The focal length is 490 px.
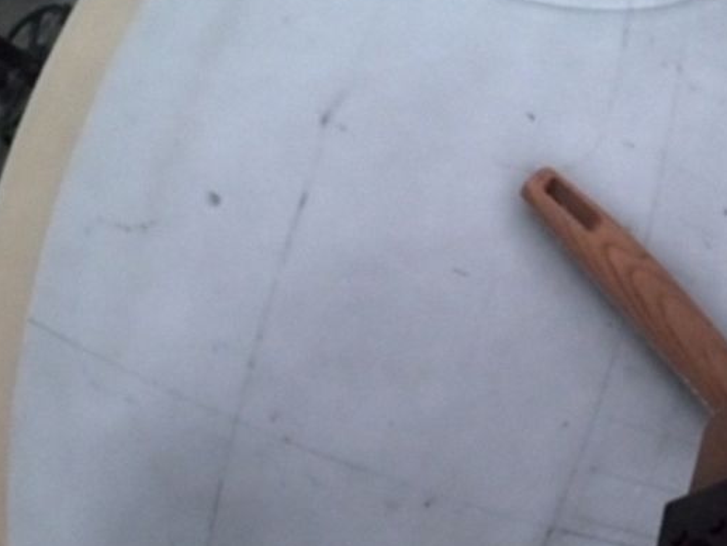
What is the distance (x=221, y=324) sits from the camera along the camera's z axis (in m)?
0.182

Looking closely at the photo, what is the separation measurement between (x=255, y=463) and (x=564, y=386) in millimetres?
118

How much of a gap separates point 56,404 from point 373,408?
0.155 metres

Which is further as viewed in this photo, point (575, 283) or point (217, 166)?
point (217, 166)

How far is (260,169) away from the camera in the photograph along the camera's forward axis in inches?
7.30

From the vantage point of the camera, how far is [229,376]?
0.179 metres

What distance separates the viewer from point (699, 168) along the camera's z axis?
15.2cm

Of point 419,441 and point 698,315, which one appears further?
point 419,441

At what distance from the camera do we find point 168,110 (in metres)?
0.198

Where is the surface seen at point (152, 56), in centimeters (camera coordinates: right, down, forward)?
(-10.2, -10.3, 20.5)

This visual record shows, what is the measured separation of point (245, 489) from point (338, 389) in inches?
2.23

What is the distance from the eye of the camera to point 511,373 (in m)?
0.159

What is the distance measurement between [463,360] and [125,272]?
0.144 meters

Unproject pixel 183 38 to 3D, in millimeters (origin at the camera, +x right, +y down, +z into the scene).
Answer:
(-86, -110, 202)

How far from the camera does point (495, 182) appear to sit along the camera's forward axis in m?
0.167

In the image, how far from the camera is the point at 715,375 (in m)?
0.125

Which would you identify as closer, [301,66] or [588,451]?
[588,451]
